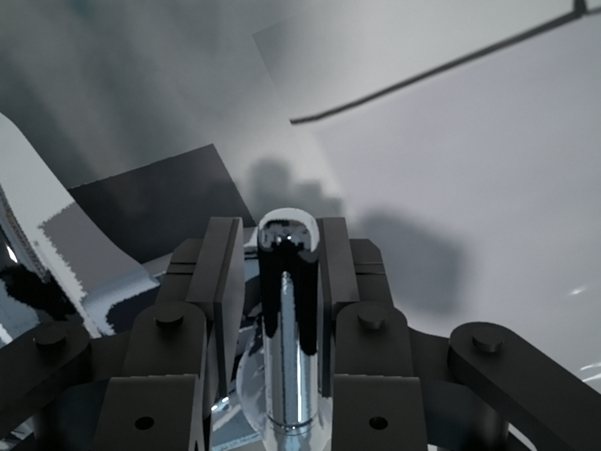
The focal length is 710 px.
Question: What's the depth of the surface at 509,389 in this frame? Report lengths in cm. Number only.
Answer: 10.5

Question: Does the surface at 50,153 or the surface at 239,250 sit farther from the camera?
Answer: surface at 50,153

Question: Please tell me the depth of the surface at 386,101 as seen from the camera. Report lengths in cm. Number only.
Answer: 19.1

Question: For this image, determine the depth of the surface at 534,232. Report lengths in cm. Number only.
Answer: 20.7

